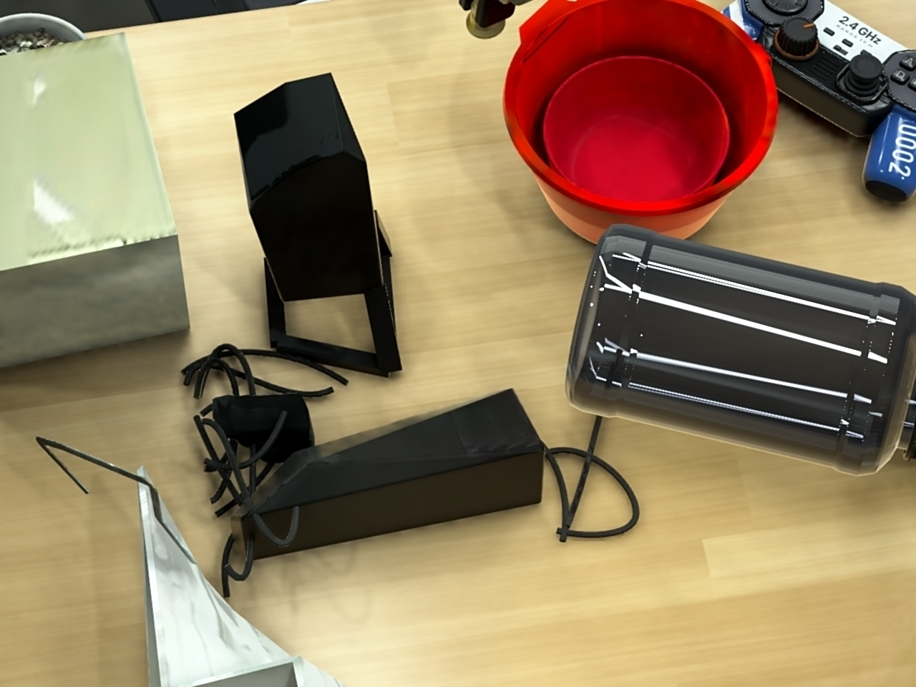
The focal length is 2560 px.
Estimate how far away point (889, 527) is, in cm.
132.2
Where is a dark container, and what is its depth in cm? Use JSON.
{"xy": [678, 298], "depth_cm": 127.8}
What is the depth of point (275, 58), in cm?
147.4
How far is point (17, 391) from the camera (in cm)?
136.3
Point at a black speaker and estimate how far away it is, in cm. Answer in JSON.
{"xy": [434, 488], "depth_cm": 128.7}
